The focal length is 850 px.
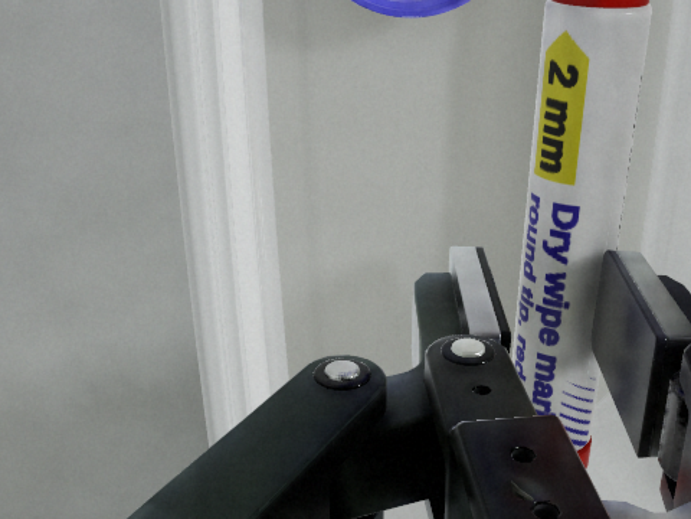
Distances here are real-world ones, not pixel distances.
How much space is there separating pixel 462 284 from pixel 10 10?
8.6 cm

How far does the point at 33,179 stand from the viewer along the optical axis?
0.15m

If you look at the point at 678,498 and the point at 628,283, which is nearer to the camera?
the point at 678,498

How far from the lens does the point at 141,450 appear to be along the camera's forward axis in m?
0.18

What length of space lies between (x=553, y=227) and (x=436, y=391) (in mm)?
59

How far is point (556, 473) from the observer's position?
0.284 ft

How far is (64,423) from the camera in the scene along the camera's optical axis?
0.17m

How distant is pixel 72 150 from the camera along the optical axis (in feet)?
0.50

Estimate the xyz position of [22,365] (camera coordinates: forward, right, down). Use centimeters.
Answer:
(16.6, -6.2, 2.0)

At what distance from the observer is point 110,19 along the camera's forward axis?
0.472ft

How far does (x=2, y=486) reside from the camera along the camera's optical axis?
0.18 metres

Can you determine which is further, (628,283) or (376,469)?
(628,283)

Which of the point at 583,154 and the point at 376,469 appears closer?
the point at 376,469

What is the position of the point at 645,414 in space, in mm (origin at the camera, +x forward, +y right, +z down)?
(131, 47, 24)

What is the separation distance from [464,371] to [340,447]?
21mm

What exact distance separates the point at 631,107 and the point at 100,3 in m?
0.09

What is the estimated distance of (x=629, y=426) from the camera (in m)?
0.14
